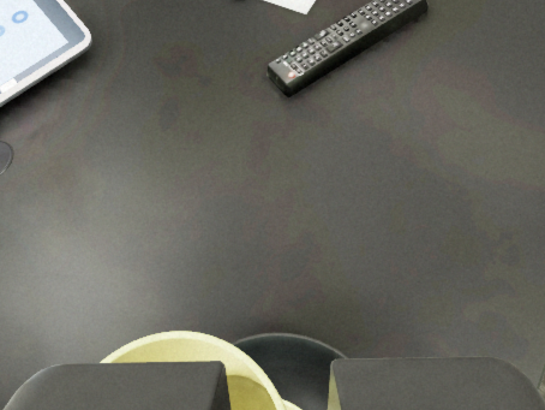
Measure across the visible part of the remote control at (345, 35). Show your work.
Physical size ≈ 4.8 cm
Endpoints: (337, 21), (357, 54)
Apparent size = √((357 − 337)² + (54 − 21)²) = 39 px
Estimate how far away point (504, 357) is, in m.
0.379
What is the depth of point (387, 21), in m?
0.546
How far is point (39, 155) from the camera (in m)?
0.535
